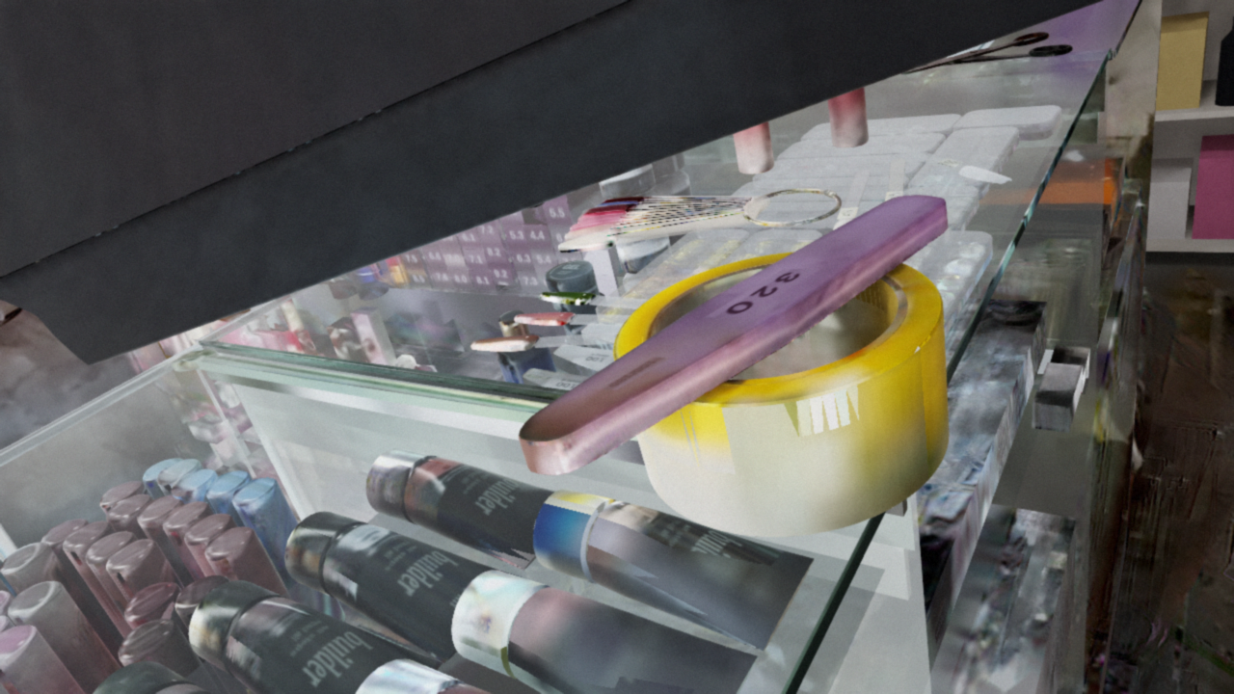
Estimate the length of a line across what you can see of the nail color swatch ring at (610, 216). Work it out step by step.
Actual size ≈ 16.6 cm
Edge pixels: (569, 228), (838, 195)
Size in pixels = √((838 - 569)² + (228 - 195)²) = 271 px
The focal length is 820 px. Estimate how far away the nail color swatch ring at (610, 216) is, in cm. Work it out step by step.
Distance = focal length · actual size / size in pixels = 820 · 16.6 / 271 = 50.2 cm
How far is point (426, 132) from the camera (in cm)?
11.9
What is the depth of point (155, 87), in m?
0.12
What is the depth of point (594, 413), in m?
0.22
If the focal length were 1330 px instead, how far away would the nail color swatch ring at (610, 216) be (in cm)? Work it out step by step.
Distance = focal length · actual size / size in pixels = 1330 · 16.6 / 271 = 81.5 cm
